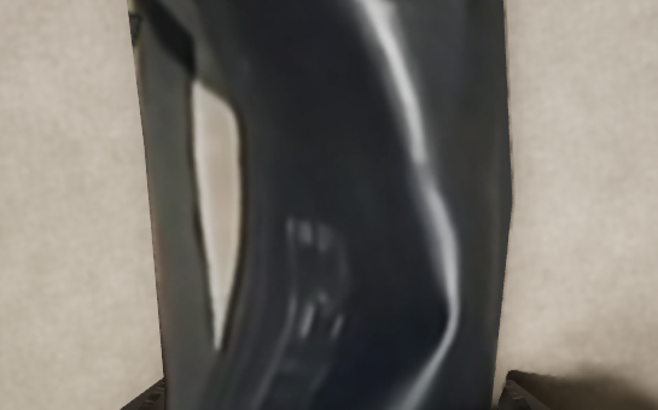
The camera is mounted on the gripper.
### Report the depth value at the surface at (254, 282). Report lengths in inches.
6.1

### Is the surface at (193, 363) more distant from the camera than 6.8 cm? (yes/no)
Yes

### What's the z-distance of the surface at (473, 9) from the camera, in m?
0.157

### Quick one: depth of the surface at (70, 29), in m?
0.180

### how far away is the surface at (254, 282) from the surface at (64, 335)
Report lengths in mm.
73

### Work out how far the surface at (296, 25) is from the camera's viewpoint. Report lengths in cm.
15.4

